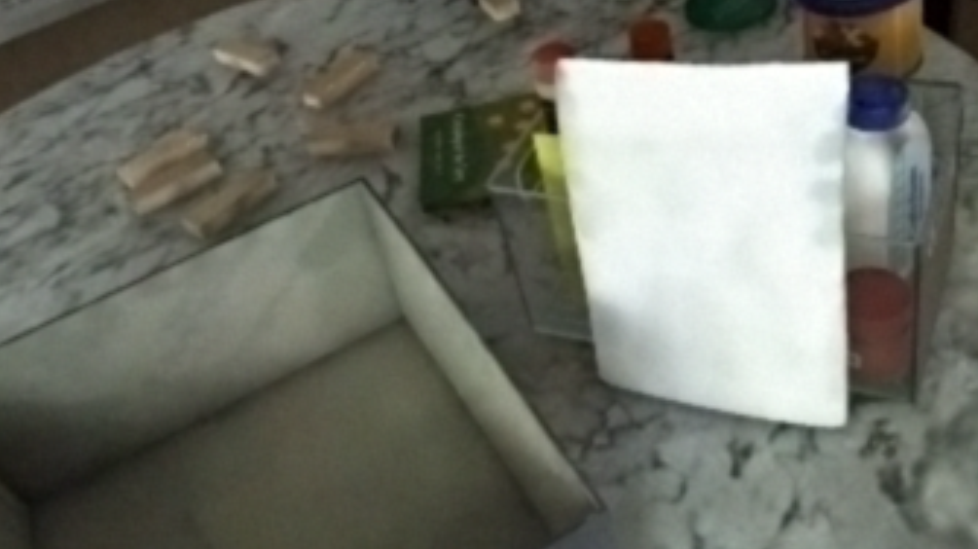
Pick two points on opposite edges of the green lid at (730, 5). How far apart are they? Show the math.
Actual size: about 8.7 cm
Opposite edges: (683, 5), (776, 5)
Size in the image = 776 - 683 = 93 px
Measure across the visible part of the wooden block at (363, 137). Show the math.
Actual size: about 8.0 cm
Opposite edges: (306, 142), (399, 135)
Size in the image = sqrt((399 - 306)^2 + (142 - 135)^2) = 93 px
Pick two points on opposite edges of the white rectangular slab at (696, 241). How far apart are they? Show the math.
Actual size: about 14.4 cm
Opposite edges: (578, 241), (843, 243)
Size in the image = sqrt((843 - 578)^2 + (243 - 241)^2) = 265 px
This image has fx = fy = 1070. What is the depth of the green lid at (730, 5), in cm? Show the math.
Depth = focal length * actual size / size in the image = 1070 * 8.7 / 93 = 100.1 cm
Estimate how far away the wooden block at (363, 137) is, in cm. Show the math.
Depth = focal length * actual size / size in the image = 1070 * 8.0 / 93 = 92.0 cm
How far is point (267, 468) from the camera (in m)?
0.643
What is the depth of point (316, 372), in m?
0.701
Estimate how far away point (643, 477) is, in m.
0.598
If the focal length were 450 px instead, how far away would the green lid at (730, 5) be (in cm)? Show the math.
Depth = focal length * actual size / size in the image = 450 * 8.7 / 93 = 42.1 cm
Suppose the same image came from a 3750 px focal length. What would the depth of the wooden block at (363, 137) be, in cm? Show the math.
Depth = focal length * actual size / size in the image = 3750 * 8.0 / 93 = 322.6 cm
